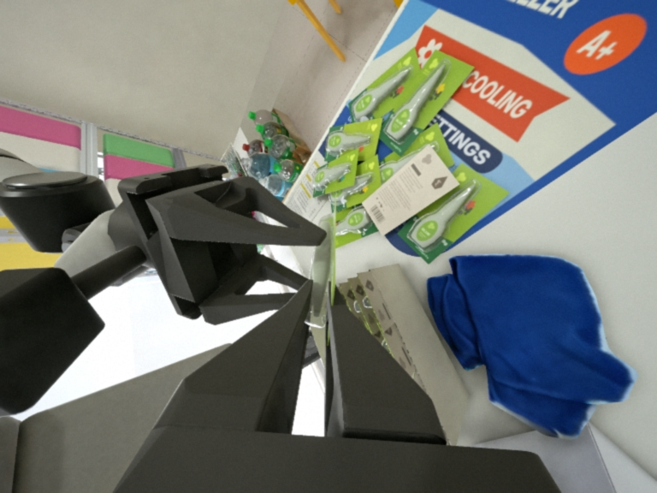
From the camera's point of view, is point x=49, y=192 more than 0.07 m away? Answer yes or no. yes
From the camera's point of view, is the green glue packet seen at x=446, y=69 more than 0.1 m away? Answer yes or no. yes
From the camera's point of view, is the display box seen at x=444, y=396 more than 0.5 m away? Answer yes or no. no
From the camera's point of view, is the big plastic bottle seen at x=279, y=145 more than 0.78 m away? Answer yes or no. yes
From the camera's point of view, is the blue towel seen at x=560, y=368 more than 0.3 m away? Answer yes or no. no
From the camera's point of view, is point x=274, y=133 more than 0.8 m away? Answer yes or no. yes
